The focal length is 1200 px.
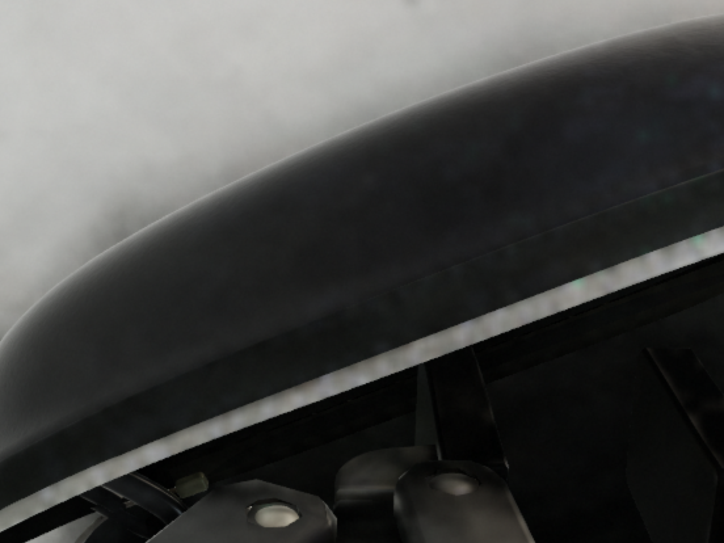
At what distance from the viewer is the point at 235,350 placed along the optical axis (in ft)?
0.435

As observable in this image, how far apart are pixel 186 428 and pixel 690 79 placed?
0.069 m

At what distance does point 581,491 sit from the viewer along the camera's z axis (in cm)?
20.6

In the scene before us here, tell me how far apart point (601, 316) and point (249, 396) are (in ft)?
0.269

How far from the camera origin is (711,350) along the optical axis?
0.199 m

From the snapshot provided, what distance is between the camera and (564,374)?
0.199 m

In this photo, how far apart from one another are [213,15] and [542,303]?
82 millimetres

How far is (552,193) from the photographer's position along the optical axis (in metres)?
0.132

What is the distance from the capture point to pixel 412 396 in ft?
0.647

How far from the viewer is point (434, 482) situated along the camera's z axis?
0.399ft

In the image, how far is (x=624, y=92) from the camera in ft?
0.455

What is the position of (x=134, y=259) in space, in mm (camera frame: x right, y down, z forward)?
(-28, -2, 148)

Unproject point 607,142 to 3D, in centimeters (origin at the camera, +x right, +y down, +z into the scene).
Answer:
(2.7, -1.4, 13.5)

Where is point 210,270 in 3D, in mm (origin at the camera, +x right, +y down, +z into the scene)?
(-18, 0, 140)

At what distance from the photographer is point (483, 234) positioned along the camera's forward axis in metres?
0.131
